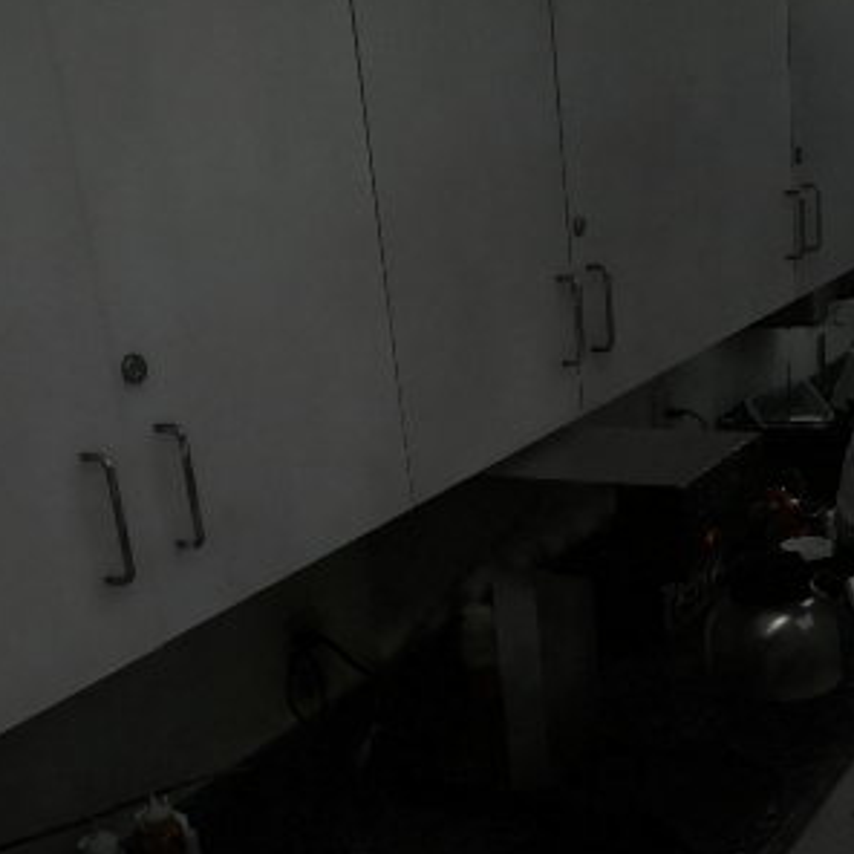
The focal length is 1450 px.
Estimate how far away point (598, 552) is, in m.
1.60
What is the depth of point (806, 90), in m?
2.37
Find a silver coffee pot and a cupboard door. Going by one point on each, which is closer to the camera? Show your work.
Silver coffee pot: at (783, 630), depth ≈ 181.4 cm
Cupboard door: at (454, 307), depth ≈ 155.9 cm
Depths: 155.9 < 181.4
Answer: cupboard door
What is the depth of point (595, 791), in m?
1.81
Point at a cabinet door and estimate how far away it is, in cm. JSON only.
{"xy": [206, 27], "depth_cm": 120.7}
